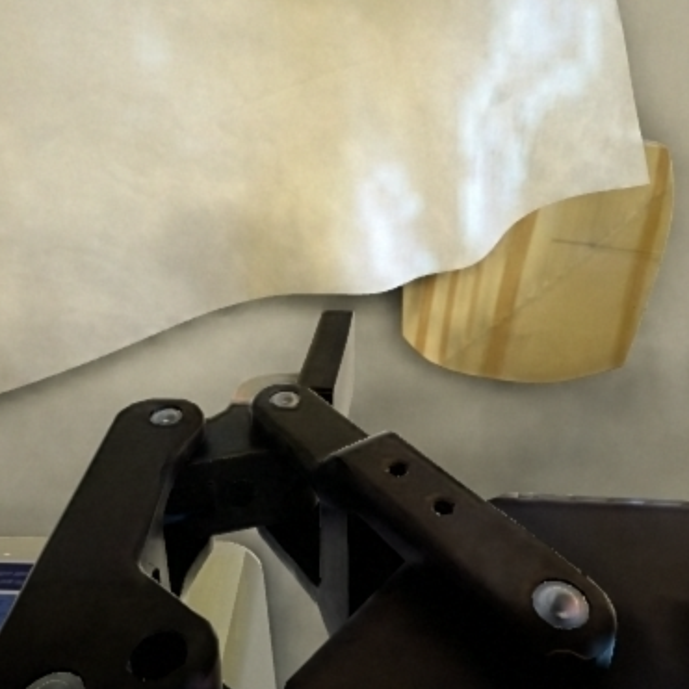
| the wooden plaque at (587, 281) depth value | 16.5 centimeters |
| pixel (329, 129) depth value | 15.2 centimeters |
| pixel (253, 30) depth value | 15.2 centimeters |
